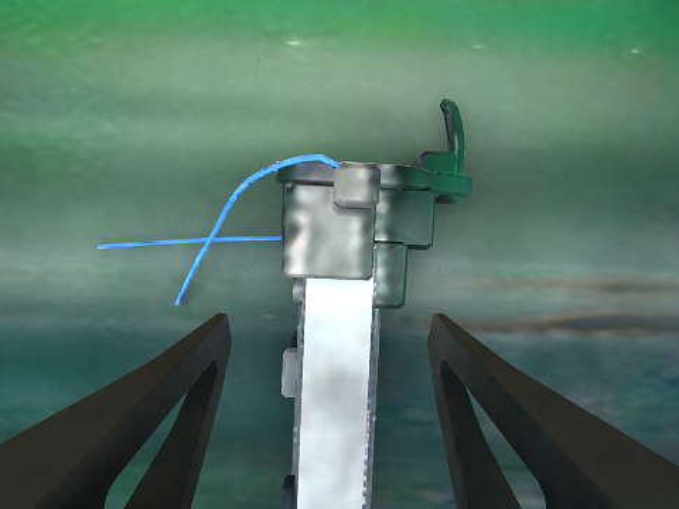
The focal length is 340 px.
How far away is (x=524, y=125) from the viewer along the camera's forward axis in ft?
0.578

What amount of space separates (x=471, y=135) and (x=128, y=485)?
0.258 meters

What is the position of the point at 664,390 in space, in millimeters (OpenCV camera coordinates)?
(174, 73, 185)

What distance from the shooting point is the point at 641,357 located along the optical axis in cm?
18.3

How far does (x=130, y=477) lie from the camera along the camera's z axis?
0.181 m

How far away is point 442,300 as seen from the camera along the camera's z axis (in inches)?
7.08

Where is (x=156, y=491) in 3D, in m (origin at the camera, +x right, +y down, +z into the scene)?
(-0.046, 0.059, 0.085)

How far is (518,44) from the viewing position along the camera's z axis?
17.4cm

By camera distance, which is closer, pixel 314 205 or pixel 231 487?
pixel 314 205

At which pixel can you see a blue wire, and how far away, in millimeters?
[289,163], 116 millimeters

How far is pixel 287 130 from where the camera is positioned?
0.174m

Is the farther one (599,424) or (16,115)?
(16,115)

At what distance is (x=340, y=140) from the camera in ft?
0.573

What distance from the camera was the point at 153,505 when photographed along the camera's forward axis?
83 mm

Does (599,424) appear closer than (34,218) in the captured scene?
Yes

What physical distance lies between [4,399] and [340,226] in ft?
0.663

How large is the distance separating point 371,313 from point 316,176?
56mm

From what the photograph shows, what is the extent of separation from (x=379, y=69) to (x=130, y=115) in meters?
0.128

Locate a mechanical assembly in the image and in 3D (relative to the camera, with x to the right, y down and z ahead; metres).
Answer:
(365, 224), at (0.010, -0.011, 0.124)
